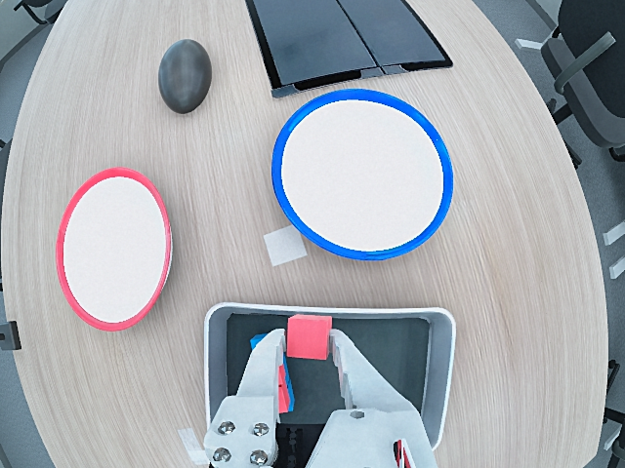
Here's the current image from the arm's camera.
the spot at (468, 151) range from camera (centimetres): 24.2
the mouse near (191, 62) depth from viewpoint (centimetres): 22.7
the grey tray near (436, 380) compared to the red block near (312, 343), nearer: red block
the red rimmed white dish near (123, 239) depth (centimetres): 22.7
